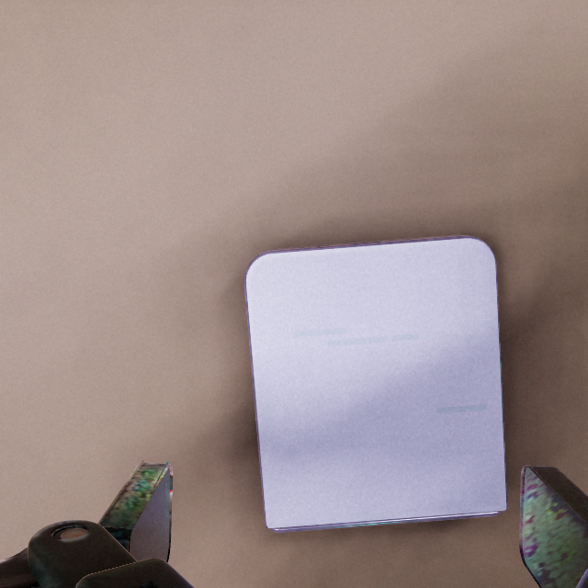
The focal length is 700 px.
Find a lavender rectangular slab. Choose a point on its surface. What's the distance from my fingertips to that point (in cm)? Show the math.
Where the fingertips would meet: pixel (349, 498), depth ≈ 16.3 cm
Lavender rectangular slab: pixel (362, 335), depth ≈ 20.6 cm
Forward = object depth - fingertip depth = 20.6 - 16.3 = 4.3 cm
Right of the fingertips ≈ 0.7 cm
Down from the fingertips ≈ -3.5 cm
Distance = √(forward² + right² + down²) = √(4.3² + 0.7² + (-3.5)²) = 5.6 cm
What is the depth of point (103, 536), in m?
0.106
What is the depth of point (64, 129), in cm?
21.5
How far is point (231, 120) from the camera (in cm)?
21.5
